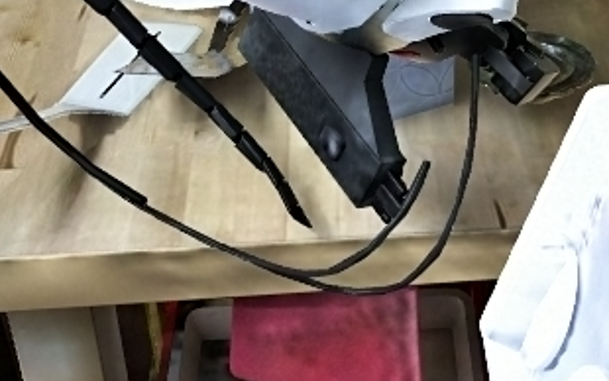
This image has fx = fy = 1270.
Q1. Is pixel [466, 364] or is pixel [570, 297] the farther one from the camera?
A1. pixel [466, 364]

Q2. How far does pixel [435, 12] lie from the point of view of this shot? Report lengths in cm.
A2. 64.4 cm

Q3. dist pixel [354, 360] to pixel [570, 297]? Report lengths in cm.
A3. 41.1 cm

